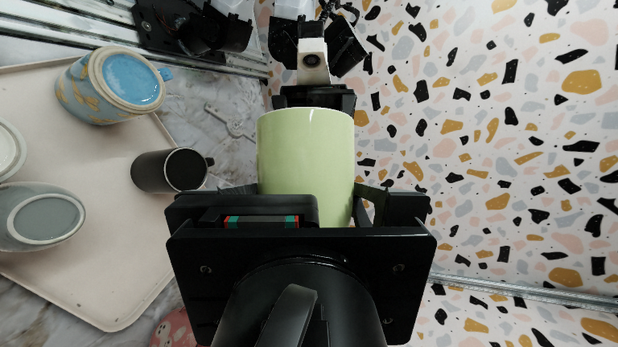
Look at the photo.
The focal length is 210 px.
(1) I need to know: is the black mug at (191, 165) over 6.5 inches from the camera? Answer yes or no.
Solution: Yes.
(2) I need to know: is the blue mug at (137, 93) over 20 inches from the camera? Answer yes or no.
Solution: No.
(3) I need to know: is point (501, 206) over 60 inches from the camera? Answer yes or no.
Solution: No.
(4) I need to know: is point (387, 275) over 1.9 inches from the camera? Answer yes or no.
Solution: Yes.
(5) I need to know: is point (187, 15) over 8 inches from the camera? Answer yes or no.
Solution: Yes.
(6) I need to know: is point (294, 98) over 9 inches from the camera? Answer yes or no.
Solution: Yes.
